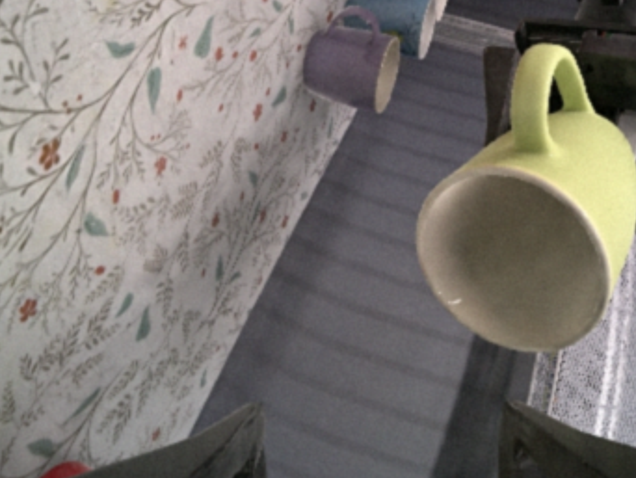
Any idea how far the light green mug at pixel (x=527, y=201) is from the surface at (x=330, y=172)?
20.5 inches
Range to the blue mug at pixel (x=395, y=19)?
21.0 inches
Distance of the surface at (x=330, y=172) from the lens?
29.7 inches
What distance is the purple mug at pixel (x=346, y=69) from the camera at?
19.1 inches
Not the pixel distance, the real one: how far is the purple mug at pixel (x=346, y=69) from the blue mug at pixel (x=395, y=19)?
4.4 inches
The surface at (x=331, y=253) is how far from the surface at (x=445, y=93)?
15.0 inches
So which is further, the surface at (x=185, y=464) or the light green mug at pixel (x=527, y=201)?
the light green mug at pixel (x=527, y=201)
